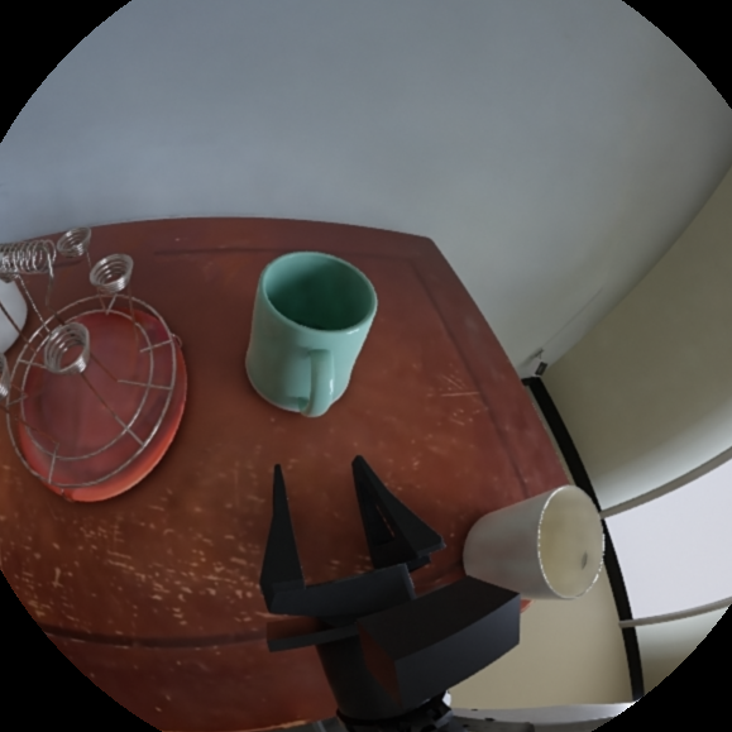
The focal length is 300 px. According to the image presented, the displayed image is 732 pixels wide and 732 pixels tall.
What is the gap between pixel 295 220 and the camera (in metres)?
0.41

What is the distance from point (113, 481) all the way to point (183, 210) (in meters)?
0.36

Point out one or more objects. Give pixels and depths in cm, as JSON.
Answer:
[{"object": "green mug", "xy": [287, 353], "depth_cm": 19.0}, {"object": "plain white mug", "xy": [553, 563], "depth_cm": 19.1}, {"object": "wire mug rack", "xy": [99, 378], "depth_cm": 19.0}]

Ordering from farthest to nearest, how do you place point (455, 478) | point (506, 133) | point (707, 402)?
point (707, 402) → point (506, 133) → point (455, 478)

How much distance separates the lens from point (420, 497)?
239 mm

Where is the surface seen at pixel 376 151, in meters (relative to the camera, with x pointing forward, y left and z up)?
(0.345, -0.012, 0.303)

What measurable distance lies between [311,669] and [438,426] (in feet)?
0.81

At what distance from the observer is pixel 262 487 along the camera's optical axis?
204mm

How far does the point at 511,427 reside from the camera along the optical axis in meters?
0.32

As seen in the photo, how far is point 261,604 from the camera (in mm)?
153

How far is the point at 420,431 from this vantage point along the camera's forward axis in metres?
0.28

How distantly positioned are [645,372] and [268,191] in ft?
5.39

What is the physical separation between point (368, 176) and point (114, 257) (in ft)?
1.20

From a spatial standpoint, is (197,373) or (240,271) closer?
(197,373)

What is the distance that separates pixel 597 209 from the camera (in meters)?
0.52

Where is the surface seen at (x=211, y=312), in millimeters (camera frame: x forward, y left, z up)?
(272, 157, 53)

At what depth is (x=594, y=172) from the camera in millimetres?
422

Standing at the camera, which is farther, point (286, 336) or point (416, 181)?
point (416, 181)
